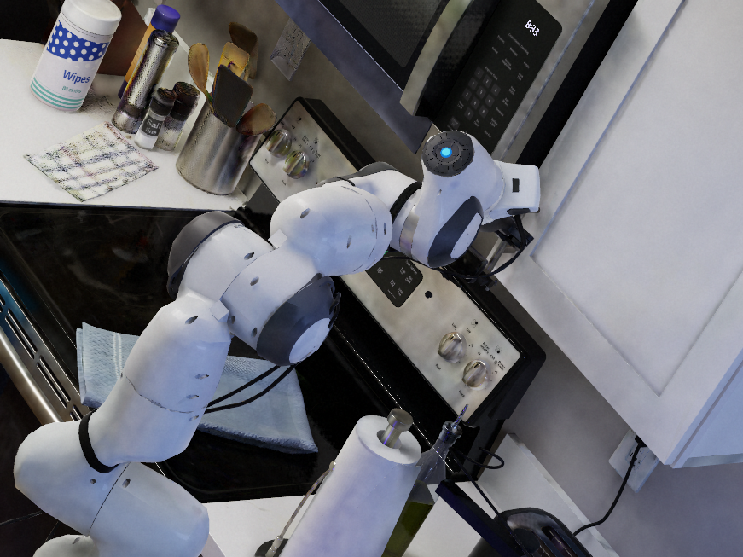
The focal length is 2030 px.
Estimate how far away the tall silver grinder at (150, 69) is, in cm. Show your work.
Real size ≈ 21.6 cm
Edges: (122, 131), (168, 31)
Size in pixels = √((168 − 122)² + (131 − 31)²) = 110 px
Distance = focal length × real size / size in pixels = 2030 × 21.6 / 110 = 398.6 cm
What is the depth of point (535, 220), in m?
2.999
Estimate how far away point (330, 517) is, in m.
2.915
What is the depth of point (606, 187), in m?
2.908
